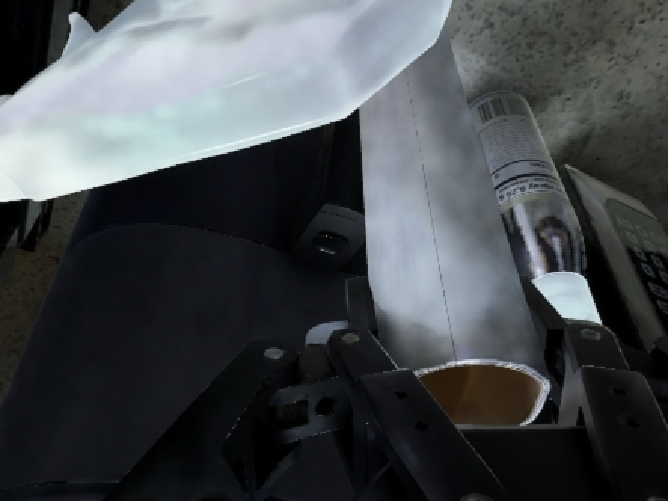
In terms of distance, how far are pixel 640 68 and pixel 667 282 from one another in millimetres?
156

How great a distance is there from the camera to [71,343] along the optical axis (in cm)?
23.3

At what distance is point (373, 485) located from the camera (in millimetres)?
86

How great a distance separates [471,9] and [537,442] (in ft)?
1.046

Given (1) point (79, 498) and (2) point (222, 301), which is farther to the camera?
(2) point (222, 301)

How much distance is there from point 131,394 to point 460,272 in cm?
15.2

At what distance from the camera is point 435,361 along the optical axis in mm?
120

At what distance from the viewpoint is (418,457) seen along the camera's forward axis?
0.080 m

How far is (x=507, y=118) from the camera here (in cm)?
35.8

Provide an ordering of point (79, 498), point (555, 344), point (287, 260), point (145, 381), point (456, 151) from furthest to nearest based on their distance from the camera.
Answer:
point (287, 260) → point (145, 381) → point (79, 498) → point (456, 151) → point (555, 344)

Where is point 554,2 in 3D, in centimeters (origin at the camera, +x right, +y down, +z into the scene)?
(14.5, -16.4, 33.5)

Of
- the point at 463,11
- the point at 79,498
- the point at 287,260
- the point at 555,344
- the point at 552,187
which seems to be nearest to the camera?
the point at 555,344

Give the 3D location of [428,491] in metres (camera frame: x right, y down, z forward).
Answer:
(0.014, 0.034, 0.074)

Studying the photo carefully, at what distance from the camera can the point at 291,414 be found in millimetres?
121

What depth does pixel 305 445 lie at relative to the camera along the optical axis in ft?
0.757

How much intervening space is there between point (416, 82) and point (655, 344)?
0.407 ft

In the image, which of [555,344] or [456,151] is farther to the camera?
[456,151]

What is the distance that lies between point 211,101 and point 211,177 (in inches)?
8.93

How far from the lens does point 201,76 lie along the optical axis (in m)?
0.080

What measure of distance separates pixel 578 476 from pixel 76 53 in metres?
0.114

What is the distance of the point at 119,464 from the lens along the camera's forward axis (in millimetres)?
198

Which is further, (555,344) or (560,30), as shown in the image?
(560,30)

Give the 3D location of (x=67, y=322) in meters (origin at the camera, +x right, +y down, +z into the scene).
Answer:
(-0.125, 0.033, 0.243)
